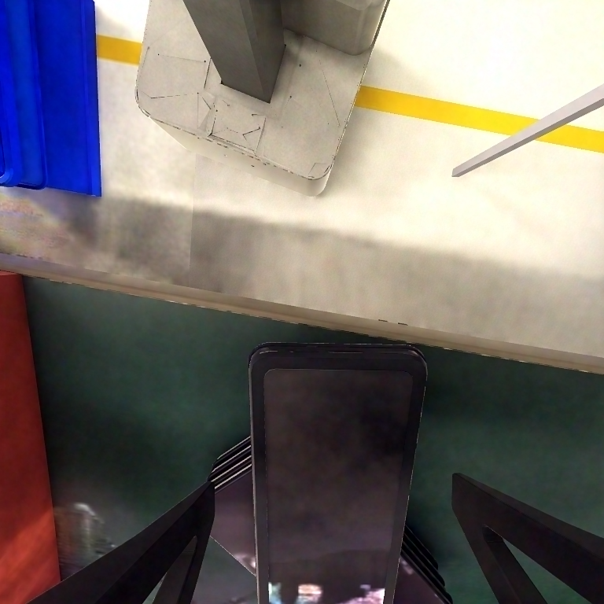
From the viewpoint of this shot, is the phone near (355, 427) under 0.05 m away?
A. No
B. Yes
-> A
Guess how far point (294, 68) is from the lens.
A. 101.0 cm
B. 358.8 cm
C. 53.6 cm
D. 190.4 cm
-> C
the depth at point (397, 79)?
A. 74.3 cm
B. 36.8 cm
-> A
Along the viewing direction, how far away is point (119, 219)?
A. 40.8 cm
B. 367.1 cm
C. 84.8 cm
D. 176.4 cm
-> C
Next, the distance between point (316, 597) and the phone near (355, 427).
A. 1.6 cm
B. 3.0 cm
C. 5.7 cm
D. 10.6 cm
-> D
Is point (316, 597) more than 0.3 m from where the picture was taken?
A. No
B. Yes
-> A
